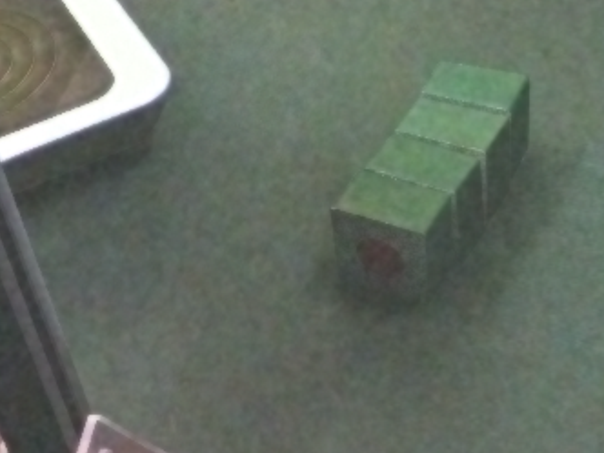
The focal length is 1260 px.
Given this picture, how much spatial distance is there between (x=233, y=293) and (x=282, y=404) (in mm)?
57

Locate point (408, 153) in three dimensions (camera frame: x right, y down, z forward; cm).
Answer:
(3.8, -2.6, 45.5)

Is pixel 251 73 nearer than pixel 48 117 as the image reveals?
No

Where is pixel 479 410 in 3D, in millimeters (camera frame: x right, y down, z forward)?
(58, 60, 414)

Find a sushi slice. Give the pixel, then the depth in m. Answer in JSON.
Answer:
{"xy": [421, 124], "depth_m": 0.466}

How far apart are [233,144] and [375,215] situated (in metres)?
0.12

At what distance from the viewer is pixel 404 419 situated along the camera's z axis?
0.41 meters

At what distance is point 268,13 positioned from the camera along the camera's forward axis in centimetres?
59.7

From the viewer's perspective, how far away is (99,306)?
1.538 ft

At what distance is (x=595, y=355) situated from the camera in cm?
42.6

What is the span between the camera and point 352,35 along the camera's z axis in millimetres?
576

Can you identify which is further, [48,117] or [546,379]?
[48,117]

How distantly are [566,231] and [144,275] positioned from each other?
15.9cm

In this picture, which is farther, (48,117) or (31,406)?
(48,117)

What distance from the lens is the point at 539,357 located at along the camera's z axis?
428mm

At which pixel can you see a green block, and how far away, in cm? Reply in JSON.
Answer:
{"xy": [486, 91], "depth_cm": 47.5}

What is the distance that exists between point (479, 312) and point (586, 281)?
0.133ft

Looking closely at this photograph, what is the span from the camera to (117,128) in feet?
1.65

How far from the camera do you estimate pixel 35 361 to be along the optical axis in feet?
1.08
